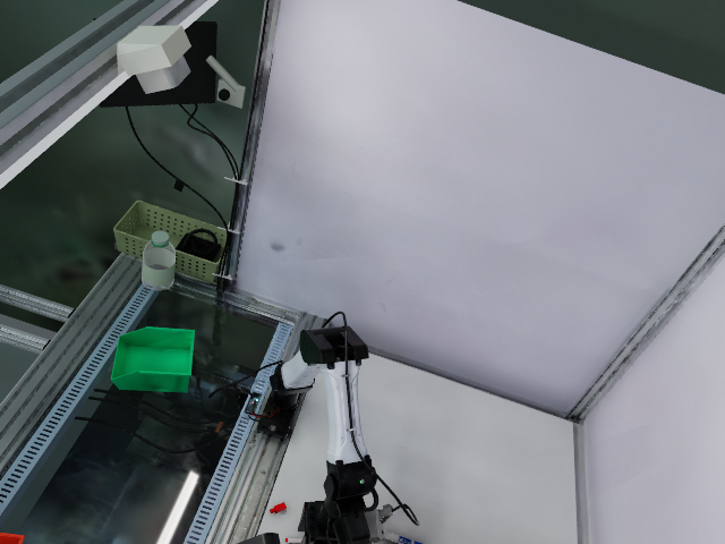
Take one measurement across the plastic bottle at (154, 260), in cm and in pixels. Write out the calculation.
True size ~ 8.1 cm
Opposite edges: (142, 260), (175, 260)
Size in pixels = 175 - 142 = 33 px
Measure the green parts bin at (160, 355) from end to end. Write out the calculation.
True size ~ 18.3 cm
Opposite edges: (115, 356), (192, 362)
Size in pixels = sqrt((192 - 115)**2 + (362 - 356)**2) = 77 px
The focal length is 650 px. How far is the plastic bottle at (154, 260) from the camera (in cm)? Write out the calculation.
Depth = focal length * true size / size in pixels = 650 * 8.1 / 33 = 159.5 cm
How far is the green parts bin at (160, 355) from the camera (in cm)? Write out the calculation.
Depth = focal length * true size / size in pixels = 650 * 18.3 / 77 = 154.5 cm
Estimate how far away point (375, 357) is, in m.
1.745
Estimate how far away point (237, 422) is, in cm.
149.7
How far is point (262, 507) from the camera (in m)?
1.369
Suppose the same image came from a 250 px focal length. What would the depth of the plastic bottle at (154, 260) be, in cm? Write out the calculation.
Depth = focal length * true size / size in pixels = 250 * 8.1 / 33 = 61.4 cm
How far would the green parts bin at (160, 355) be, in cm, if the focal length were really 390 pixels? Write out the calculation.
Depth = focal length * true size / size in pixels = 390 * 18.3 / 77 = 92.7 cm
